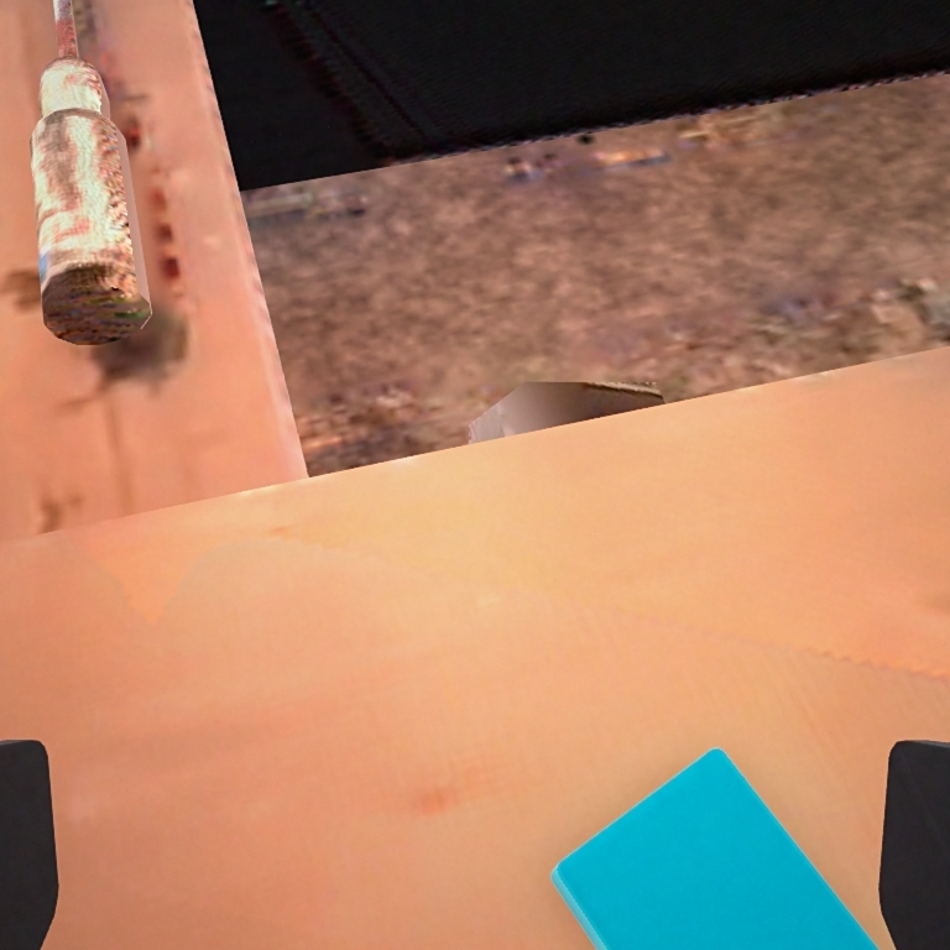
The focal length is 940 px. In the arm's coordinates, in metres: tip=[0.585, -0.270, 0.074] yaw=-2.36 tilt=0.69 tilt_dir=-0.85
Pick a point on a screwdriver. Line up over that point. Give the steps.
Screwdriver: at (102, 202)
Spot straight below the gripper: (442, 934)
Error right in the picture: about -0.099 m
Error up in the picture: about 0.187 m
Picture right, in the arm's axes = (cos(yaw), sin(yaw)) = (cos(-2.36), sin(-2.36)) = (-0.710, -0.704)
Picture up, in the arm's axes = (-sin(yaw), cos(yaw)) = (0.704, -0.710)
Move = error right * picture right + error up * picture up = -0.099 * (-0.710, -0.704) + 0.187 * (0.704, -0.710) = (0.202, -0.063) m
New position = tip + move = (0.585, -0.270) + (0.202, -0.063) = (0.787, -0.333) m
Distance to move = sqrt(0.202^2 + (-0.063)^2) = 0.212 m
Already lined up (within 0.02 m)? 0.212 >= 0.02, so no
